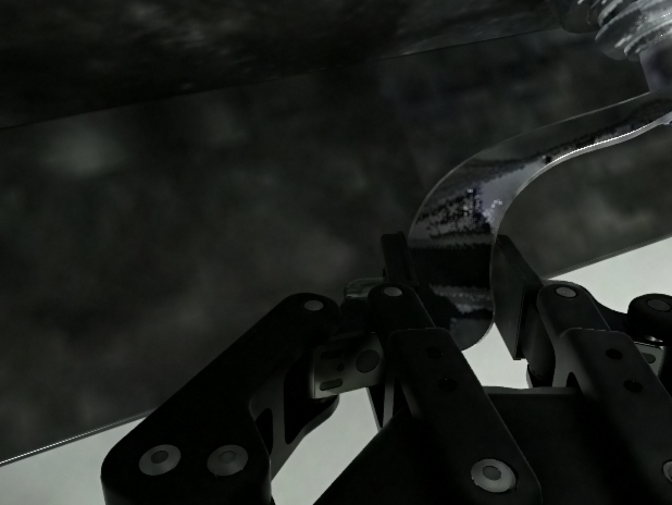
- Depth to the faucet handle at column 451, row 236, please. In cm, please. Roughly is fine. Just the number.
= 16
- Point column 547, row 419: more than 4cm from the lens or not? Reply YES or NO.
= YES
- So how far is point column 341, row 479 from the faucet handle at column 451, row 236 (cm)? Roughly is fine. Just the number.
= 9
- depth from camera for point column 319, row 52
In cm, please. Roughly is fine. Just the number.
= 18
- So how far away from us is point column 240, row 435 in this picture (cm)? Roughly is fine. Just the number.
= 8
